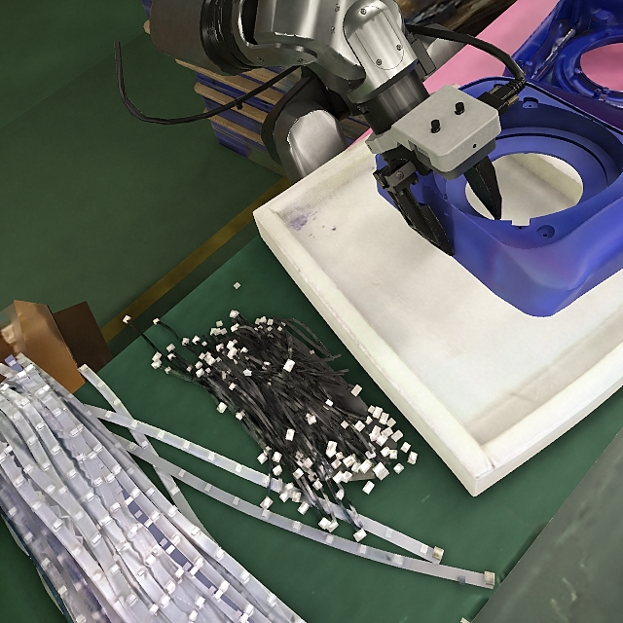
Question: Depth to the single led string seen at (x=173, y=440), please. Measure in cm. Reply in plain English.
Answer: About 55.4 centimeters.

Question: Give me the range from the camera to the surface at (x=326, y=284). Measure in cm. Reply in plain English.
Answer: Depth: 57.0 centimeters.

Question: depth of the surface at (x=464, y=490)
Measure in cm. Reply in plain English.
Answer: 49.3 centimeters, roughly.

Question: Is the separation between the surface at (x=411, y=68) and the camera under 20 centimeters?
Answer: No.

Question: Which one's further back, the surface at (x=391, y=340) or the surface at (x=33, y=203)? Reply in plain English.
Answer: The surface at (x=33, y=203).

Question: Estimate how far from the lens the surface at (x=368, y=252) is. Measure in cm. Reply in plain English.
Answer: Around 61.3 centimeters.

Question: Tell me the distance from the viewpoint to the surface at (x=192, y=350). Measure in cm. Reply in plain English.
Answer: About 60.2 centimeters.

